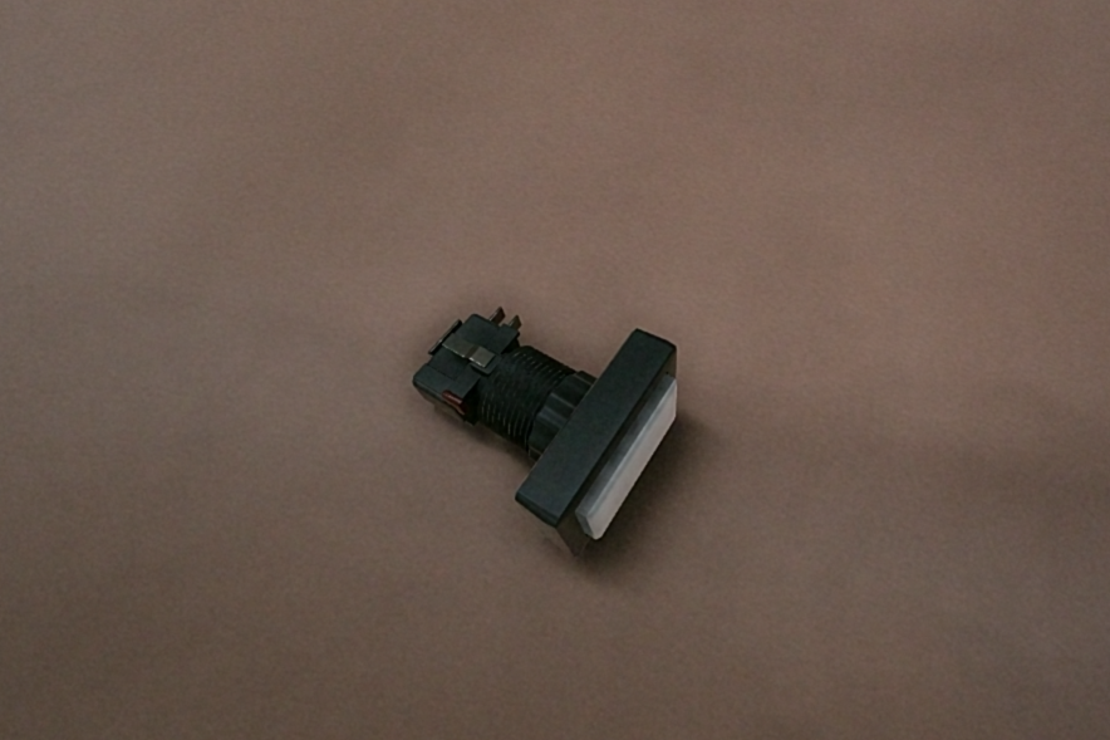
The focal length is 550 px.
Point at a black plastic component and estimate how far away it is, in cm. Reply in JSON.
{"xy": [502, 385], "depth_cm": 13.6}
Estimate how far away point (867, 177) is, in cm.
21.3
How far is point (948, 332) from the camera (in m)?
0.185
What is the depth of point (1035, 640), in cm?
14.4
